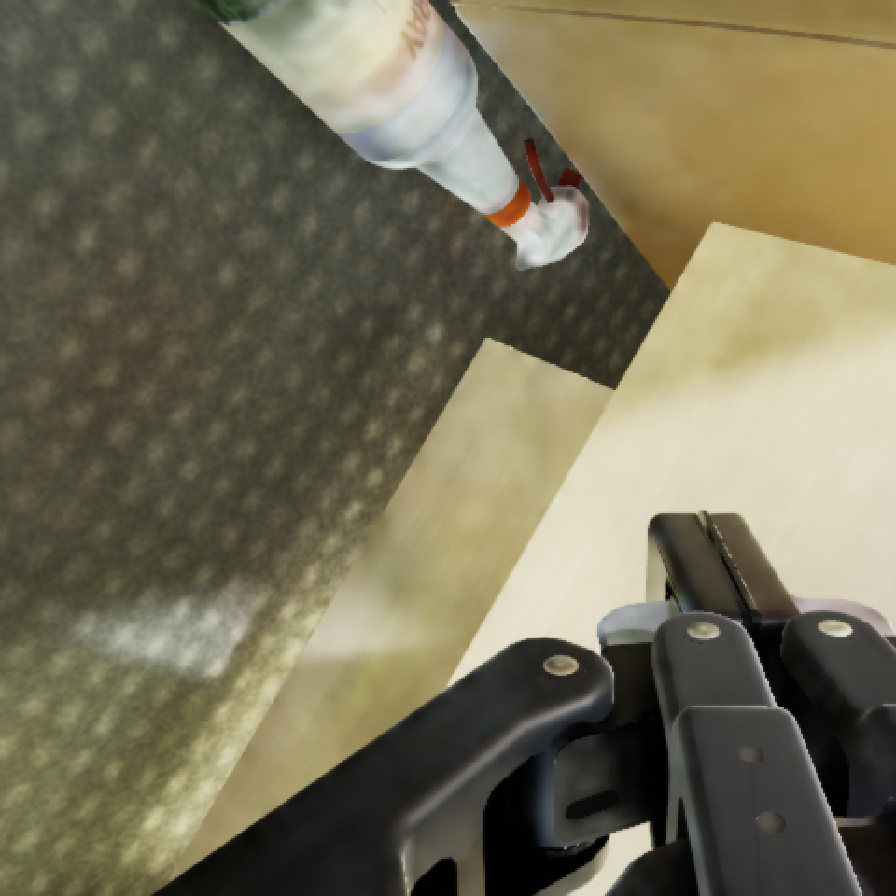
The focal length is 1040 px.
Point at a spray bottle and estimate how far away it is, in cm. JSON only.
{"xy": [355, 49], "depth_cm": 51.3}
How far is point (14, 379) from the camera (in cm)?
53.3
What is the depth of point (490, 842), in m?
0.120
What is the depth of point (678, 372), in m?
0.241
